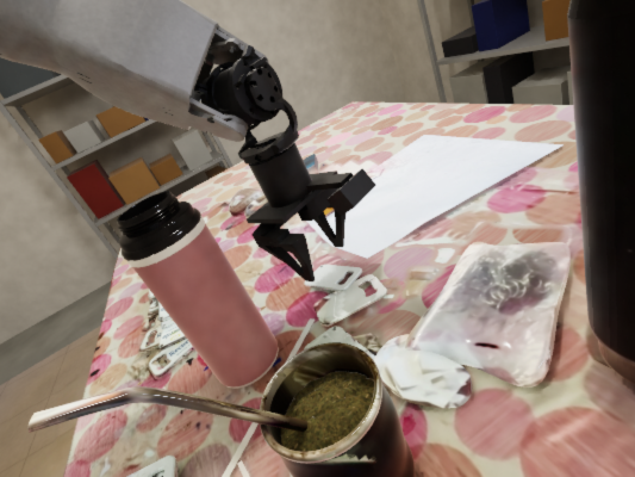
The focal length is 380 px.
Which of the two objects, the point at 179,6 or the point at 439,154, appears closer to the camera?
the point at 179,6

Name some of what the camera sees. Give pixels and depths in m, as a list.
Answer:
- metal drinking straw (136, 392): 0.187 m
- pink thermos (220, 307): 0.352 m
- black mate cup (372, 445): 0.208 m
- blank bottle opener (329, 279): 0.486 m

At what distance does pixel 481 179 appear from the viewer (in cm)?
55.6

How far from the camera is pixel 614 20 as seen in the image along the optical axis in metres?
0.156

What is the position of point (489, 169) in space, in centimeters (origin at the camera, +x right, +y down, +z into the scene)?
(25.7, -10.3, 57.3)

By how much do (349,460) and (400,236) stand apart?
0.349m

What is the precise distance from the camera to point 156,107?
364 millimetres

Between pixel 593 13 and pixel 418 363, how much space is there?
0.835 feet

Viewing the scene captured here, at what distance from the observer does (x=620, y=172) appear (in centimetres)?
18.6

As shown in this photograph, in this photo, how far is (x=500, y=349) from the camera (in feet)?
0.988

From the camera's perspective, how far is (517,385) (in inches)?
11.36

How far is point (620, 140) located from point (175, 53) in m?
0.332

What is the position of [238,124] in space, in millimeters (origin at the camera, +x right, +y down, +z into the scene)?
(-77, -112, 371)

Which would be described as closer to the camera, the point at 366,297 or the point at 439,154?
the point at 366,297

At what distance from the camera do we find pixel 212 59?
0.399 meters

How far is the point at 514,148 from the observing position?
0.600m

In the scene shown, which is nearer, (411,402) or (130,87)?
(411,402)

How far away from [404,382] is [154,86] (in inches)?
12.91
